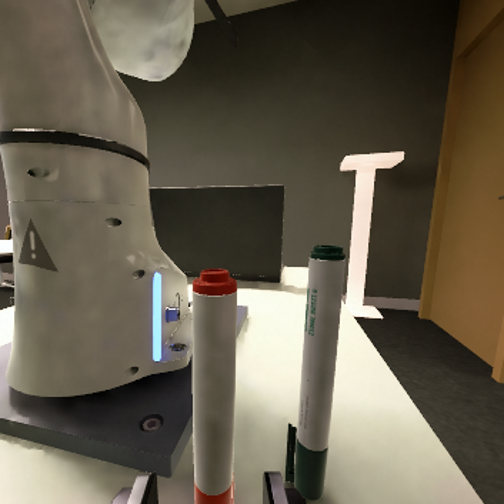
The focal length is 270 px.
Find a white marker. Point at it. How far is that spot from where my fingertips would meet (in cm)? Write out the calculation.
Where the fingertips would meet: pixel (210, 484), depth ≈ 10.5 cm
White marker: pixel (219, 429), depth ≈ 10.4 cm
Ahead = object depth − fingertip depth = 10.4 − 10.5 = -0.1 cm
Right of the fingertips ≈ 0.3 cm
Down from the fingertips ≈ -2.2 cm
Straight-line distance = √(ahead² + right² + down²) = √((-0.1)² + 0.3² + (-2.2)²) = 2.2 cm
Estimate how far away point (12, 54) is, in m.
0.163
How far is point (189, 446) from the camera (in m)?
0.186
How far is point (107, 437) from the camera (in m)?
0.177
